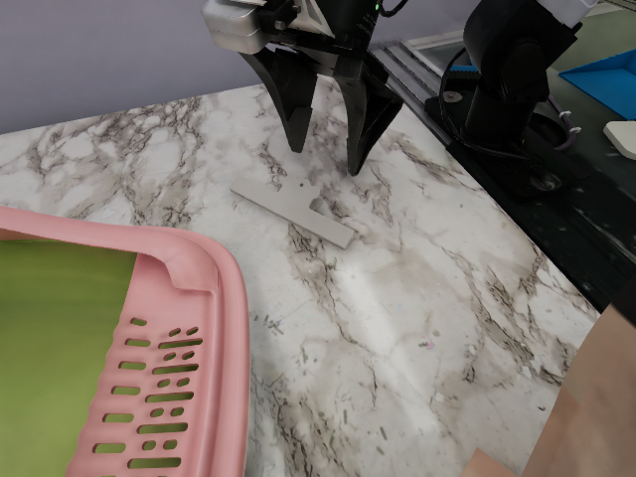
the point at (452, 213) camera range ... 35.2 centimeters
depth to the point at (276, 38) ... 27.3 centimeters
distance camera to the point at (77, 342) ... 27.7 centimeters
Euclidean the point at (438, 398)–the point at (301, 196) ... 21.4 centimeters
depth of the point at (301, 196) ... 35.3 centimeters
point-to-point distance the point at (276, 38)–the point at (77, 342) ... 28.6 centimeters
the point at (106, 400) depth from viewpoint ... 16.5 centimeters
